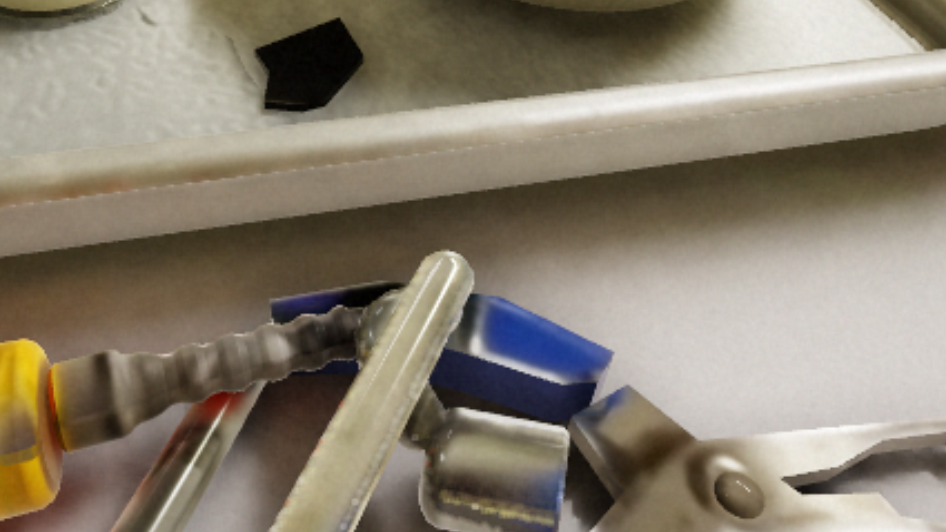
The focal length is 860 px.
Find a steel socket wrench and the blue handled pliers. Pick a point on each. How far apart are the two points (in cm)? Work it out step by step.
Steel socket wrench: pixel (499, 452), depth ≈ 10.9 cm
Blue handled pliers: pixel (646, 479), depth ≈ 11.8 cm
Gap in the image plane ≈ 2.2 cm
Depth gap = 11.8 - 10.9 = 0.9 cm
Straight-line distance = √(gap in the image plane² + depth gap²) = √(2.2² + 0.9²) = 2.4 cm
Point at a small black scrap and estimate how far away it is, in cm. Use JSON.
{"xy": [317, 72], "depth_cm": 18.5}
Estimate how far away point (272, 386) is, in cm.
13.3
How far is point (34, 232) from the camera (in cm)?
14.0
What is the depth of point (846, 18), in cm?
21.8
